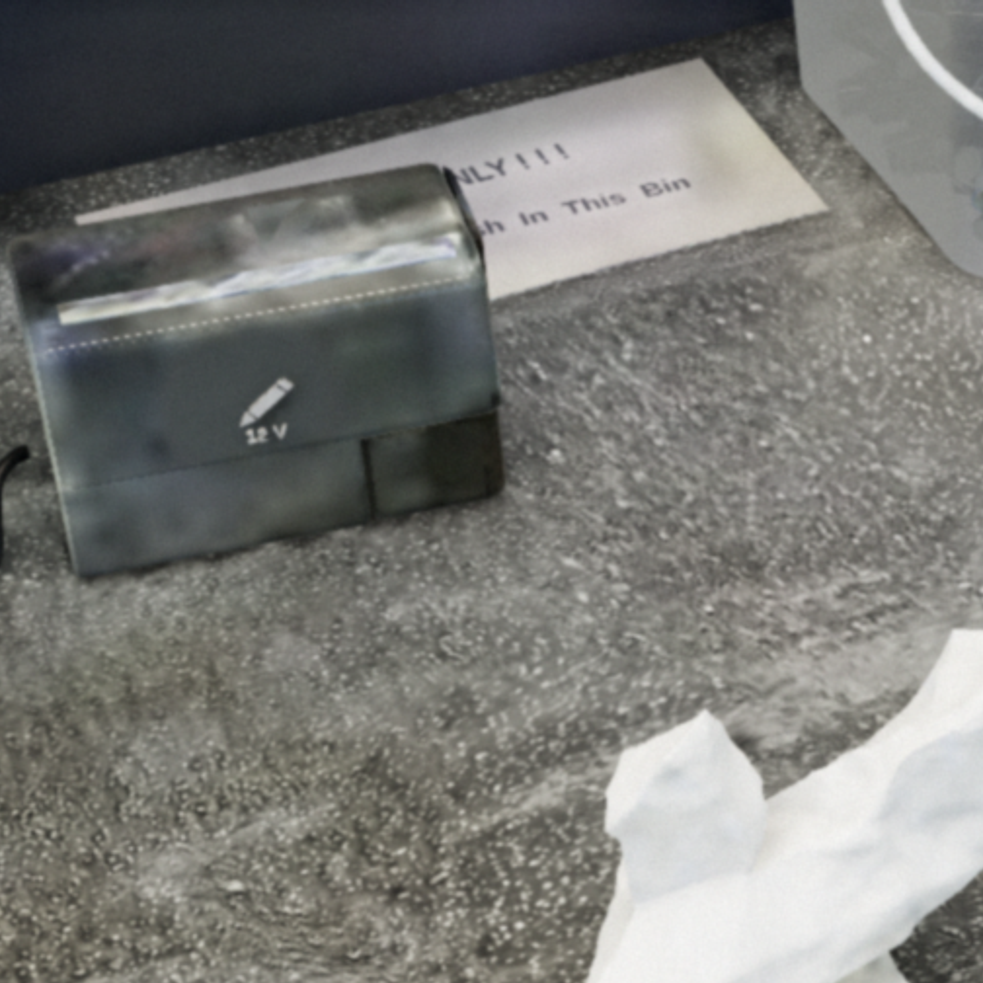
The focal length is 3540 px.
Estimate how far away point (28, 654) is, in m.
1.209
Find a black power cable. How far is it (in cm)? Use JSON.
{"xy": [4, 467], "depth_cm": 123.6}
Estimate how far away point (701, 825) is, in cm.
97.8
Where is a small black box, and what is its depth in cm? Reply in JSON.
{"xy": [272, 396], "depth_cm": 120.3}
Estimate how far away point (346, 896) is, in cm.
111.0
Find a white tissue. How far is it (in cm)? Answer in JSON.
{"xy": [790, 976], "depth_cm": 99.8}
